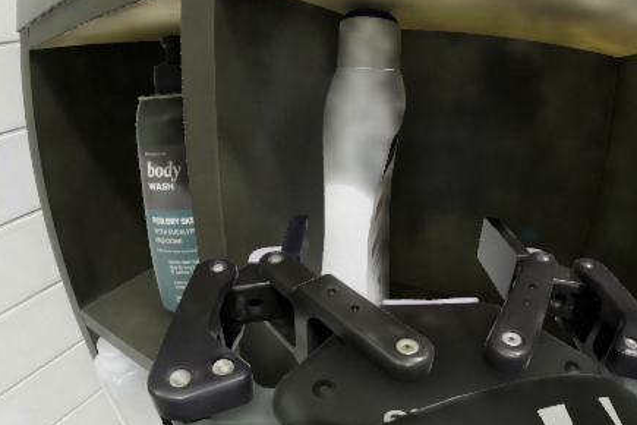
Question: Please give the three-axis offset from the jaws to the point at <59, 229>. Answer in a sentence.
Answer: 25.8cm to the left, 3.8cm down and 6.6cm forward to get there.

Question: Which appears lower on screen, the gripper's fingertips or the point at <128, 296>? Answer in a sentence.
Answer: The point at <128, 296> is lower in the image.

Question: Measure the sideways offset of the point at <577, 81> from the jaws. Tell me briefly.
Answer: Estimate: 15.5cm to the right.

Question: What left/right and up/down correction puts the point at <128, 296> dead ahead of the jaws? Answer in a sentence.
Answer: Move 22.0cm to the left and 11.9cm down.

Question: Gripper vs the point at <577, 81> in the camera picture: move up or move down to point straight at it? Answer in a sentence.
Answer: Head up to aim at the point at <577, 81>.

